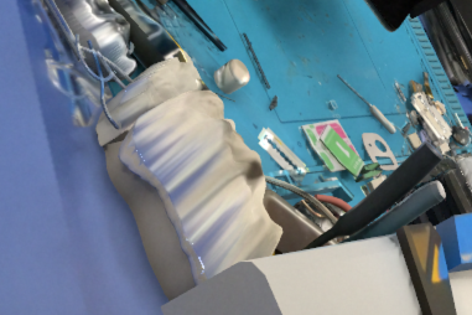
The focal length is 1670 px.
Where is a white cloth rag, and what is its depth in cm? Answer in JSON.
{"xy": [191, 233], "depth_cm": 92.6}
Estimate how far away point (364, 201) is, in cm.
97.1
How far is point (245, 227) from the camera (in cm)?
93.9
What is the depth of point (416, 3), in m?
1.186
